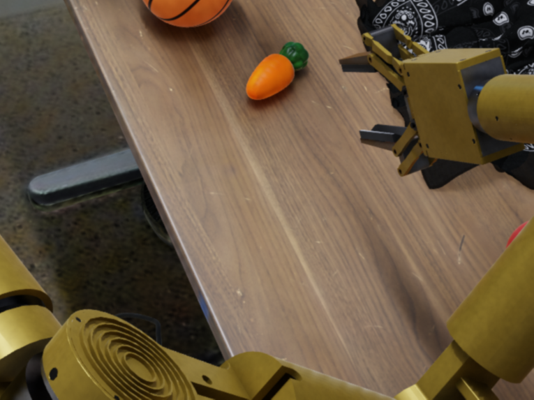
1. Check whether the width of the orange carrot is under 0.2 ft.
Yes.
